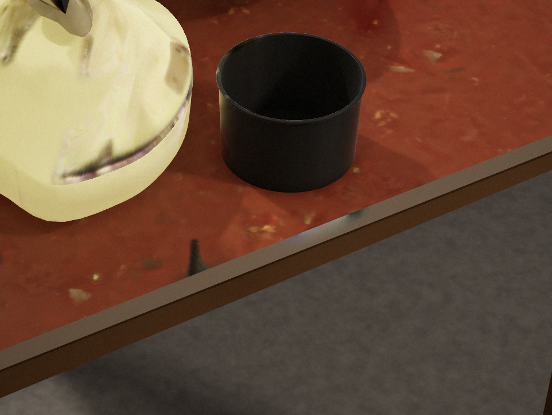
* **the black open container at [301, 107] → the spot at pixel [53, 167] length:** 9.5 in
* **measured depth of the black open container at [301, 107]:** 51.2 in
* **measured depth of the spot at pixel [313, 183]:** 48.2 in
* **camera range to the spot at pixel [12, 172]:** 45.3 in
